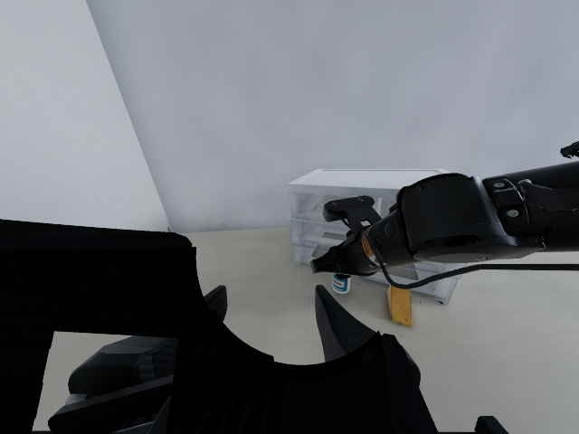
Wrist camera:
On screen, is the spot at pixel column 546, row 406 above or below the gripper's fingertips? Below.
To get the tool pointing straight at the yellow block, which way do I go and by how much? 231 mm right; 142 mm down.
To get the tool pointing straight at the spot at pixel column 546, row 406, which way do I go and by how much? 334 mm right; 188 mm down.
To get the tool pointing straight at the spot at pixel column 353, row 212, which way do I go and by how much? 110 mm right; 41 mm up.
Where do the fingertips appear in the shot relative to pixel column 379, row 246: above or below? Below.
